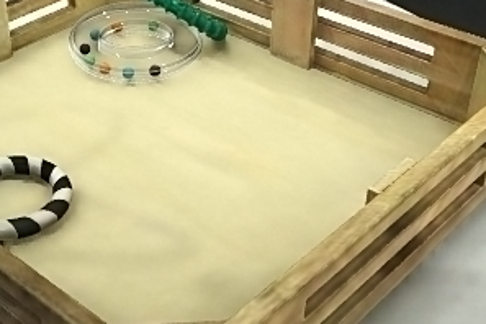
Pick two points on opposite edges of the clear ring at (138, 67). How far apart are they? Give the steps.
Actual size ≈ 8.2 cm
Edge pixels: (69, 42), (202, 42)
Size in pixels = 202 − 69 = 133 px
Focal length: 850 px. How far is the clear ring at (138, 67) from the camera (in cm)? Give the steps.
Distance from the camera = focal length × actual size / size in pixels = 850 × 8.2 / 133 = 52.4 cm
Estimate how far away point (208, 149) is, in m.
0.455
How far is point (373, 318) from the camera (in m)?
0.354
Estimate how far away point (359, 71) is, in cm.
50.2
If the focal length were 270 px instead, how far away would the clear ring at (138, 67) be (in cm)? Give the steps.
Distance from the camera = focal length × actual size / size in pixels = 270 × 8.2 / 133 = 16.6 cm
